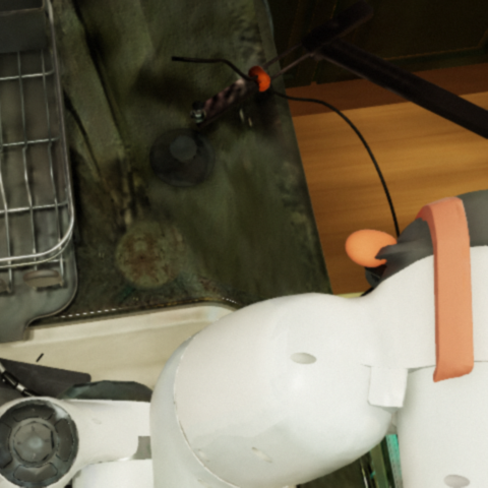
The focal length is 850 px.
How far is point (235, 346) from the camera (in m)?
0.462
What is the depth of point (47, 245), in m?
1.036
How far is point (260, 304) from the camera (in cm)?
48.3
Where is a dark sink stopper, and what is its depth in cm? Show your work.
Pixel: (192, 161)
Endpoints: (149, 157), (215, 157)
Size in pixels = 215 - 149 = 66 px
Real size ~ 8.5 cm
Depth = focal length * real size / size in pixels = 850 * 8.5 / 66 = 109.5 cm
